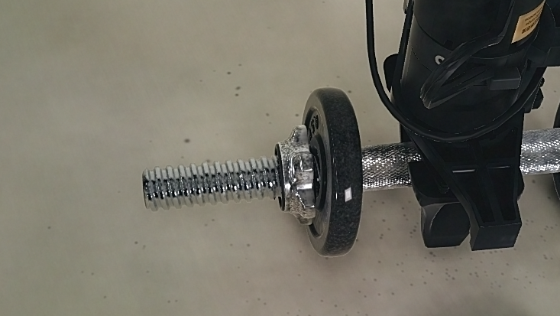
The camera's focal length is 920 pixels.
For this image, is the spot at pixel (295, 282) less than 100 cm away from the camera? True or false? True.
depth of the black plate @ (330, 121)
[centimeters] Just the number. 47.0
The spot at pixel (544, 211) — depth? [centimeters] Just the number. 54.8
depth from camera for the silver star nut @ (299, 147)
[centimeters] Just the number. 49.3
Depth-wise, which is further back, the spot at pixel (230, 43) or the silver dumbbell bar @ (170, 188)? spot at pixel (230, 43)
How far apart, point to point, are the black plate @ (330, 121) and the silver dumbbell bar @ (170, 188)? [centimeters] Just the number. 9.2
